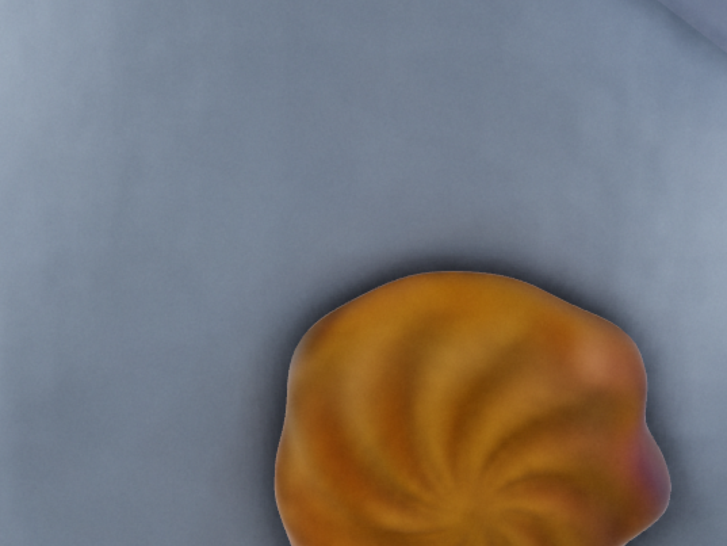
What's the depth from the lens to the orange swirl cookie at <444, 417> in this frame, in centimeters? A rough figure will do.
Somewhere near 12 centimeters.
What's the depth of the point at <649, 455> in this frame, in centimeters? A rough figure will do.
Somewhere near 13 centimeters.
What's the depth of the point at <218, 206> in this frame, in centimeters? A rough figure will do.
Somewhere near 13 centimeters.
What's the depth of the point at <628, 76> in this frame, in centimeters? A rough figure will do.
Somewhere near 12 centimeters.
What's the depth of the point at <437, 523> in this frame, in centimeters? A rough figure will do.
Somewhere near 12 centimeters.
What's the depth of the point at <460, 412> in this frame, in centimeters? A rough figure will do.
Somewhere near 12 centimeters.
